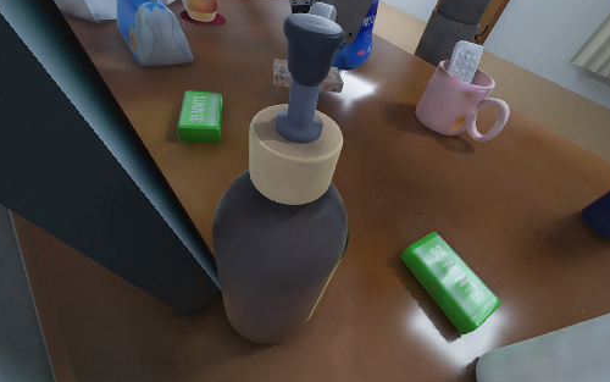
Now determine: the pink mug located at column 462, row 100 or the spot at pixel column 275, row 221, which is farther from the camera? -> pink mug located at column 462, row 100
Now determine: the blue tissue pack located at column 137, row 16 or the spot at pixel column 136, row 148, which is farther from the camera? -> blue tissue pack located at column 137, row 16
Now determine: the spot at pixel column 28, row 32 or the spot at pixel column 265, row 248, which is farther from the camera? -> spot at pixel column 265, row 248
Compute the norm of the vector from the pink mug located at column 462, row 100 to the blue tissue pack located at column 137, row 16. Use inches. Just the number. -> 20.1
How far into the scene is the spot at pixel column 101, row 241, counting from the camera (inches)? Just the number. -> 4.4
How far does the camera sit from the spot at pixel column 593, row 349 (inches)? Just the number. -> 5.2
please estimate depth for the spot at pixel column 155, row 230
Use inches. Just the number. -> 5.0
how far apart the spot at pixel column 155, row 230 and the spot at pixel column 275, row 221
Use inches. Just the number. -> 2.2
